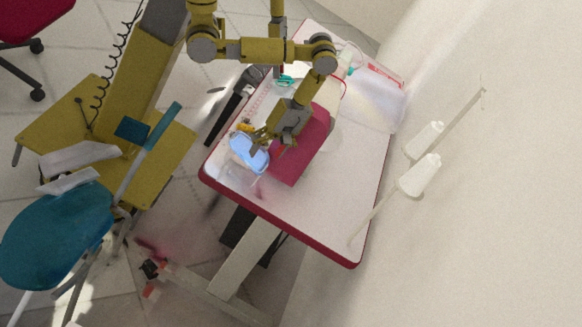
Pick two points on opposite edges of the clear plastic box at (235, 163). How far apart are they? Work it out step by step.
Physical span: about 12.6 cm
Edge pixels: (225, 153), (255, 182)
Span in pixels = sqrt((255 - 225)^2 + (182 - 153)^2) = 42 px
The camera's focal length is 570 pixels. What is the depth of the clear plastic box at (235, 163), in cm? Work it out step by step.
Distance from the camera = focal length * physical span / span in pixels = 570 * 12.6 / 42 = 171.0 cm
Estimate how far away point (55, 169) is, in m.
1.681
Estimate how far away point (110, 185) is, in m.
1.990
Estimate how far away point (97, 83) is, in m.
2.303
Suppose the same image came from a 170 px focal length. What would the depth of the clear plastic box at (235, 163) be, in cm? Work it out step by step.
Distance from the camera = focal length * physical span / span in pixels = 170 * 12.6 / 42 = 51.0 cm
